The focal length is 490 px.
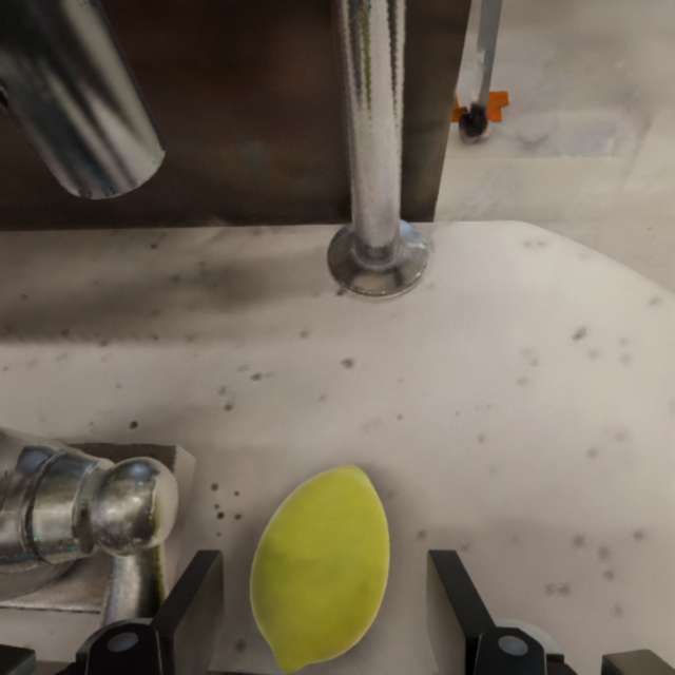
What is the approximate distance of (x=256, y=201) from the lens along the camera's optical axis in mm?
219

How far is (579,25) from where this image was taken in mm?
1191

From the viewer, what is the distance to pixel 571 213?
36.38 inches

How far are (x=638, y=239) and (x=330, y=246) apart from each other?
870 millimetres

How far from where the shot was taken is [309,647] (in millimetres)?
125

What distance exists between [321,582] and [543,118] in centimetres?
115.4

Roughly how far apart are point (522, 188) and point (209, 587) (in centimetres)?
99.8

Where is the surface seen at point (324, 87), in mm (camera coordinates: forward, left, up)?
(168, 5, 86)

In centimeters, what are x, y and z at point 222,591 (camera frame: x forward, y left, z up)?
(12.6, 3.0, -6.5)

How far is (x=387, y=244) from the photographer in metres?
0.196

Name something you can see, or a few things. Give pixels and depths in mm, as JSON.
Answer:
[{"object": "grey furniture leg", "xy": [482, 123], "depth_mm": 976}, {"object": "yellow toy lemon", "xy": [304, 593], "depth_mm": 126}]

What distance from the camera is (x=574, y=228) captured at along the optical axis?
0.907m

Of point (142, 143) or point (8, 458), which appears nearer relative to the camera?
point (142, 143)

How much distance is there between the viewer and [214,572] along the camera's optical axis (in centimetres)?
12.0

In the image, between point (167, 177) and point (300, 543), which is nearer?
point (300, 543)

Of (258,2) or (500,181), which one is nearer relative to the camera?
(258,2)

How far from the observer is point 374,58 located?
0.411 ft

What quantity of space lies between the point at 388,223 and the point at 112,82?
0.128m
